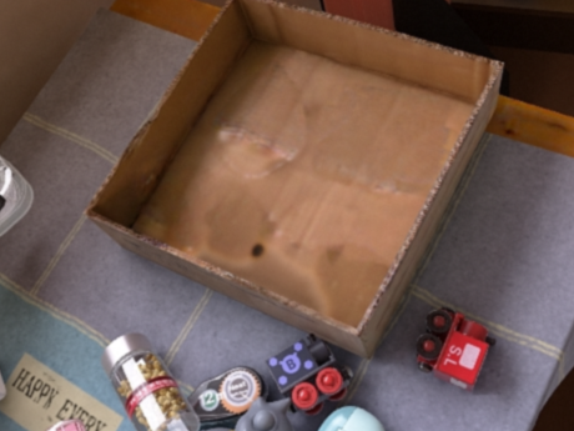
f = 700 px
The clear capsule jar at (x=162, y=414) is at a depth of five hundred two millimetres.
The red toy train at (x=449, y=362) is at a depth of five hundred six millimetres.
The point at (x=523, y=41) is at a depth of one thousand two hundred sixty-one millimetres.
The brown cardboard box at (x=372, y=126) is at a depth of six hundred fifteen millimetres.
